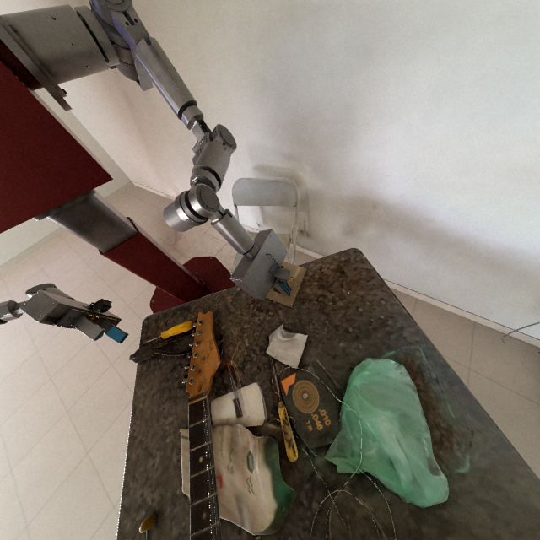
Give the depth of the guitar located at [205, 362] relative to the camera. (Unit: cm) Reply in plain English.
The camera sees the guitar located at [205, 362] at a depth of 37.7 cm.

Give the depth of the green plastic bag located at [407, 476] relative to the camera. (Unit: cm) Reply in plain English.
The camera sees the green plastic bag located at [407, 476] at a depth of 26.4 cm.

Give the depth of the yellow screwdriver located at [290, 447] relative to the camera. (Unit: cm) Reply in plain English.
The camera sees the yellow screwdriver located at [290, 447] at a depth of 30.8 cm.

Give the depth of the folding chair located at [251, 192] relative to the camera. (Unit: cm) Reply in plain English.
The camera sees the folding chair located at [251, 192] at a depth of 90.2 cm.

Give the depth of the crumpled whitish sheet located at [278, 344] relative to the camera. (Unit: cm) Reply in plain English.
The camera sees the crumpled whitish sheet located at [278, 344] at a depth of 40.1 cm.

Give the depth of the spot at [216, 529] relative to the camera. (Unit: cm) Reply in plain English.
The camera sees the spot at [216, 529] at a depth of 23.4 cm.

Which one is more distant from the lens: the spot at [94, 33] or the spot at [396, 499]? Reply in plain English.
Between the spot at [94, 33] and the spot at [396, 499], the object deeper in the scene is the spot at [94, 33].

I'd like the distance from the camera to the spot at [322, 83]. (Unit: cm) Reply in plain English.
The spot at [322, 83] is at a depth of 59.3 cm.

